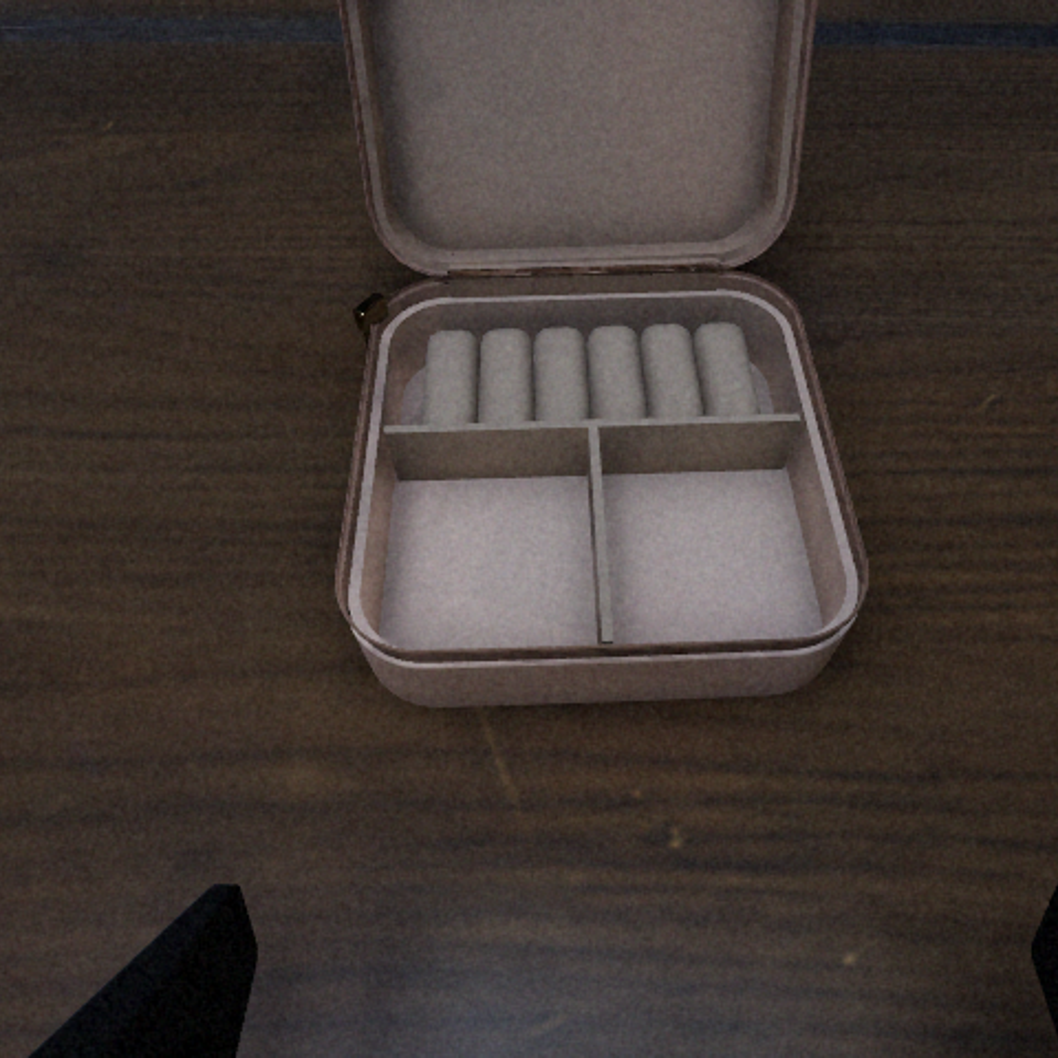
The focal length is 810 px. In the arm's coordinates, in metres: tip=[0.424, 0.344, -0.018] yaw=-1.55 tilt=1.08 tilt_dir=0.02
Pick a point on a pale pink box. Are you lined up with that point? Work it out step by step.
Pale pink box: pixel (503, 459)
Where the gripper would land if lowered vertically: (627, 951)
Offset right in the image: about -0.025 m
Offset up in the image: about 0.098 m
Image right, in the arm's axes = (cos(yaw), sin(yaw)) = (cos(-1.55), sin(-1.55)) = (0.021, -1.000)
Image up, in the arm's axes = (-sin(yaw), cos(yaw)) = (1.000, 0.021)
Move = offset right * image right + offset up * image up = -0.025 * (0.021, -1.000) + 0.098 * (1.000, 0.021) = (0.097, 0.027) m
New position = tip + move = (0.424, 0.344) + (0.097, 0.027) = (0.521, 0.371) m
Length of the move = sqrt(0.097^2 + 0.027^2) = 0.101 m
Lined up (within 0.02 m)? 0.101 >= 0.02, so no
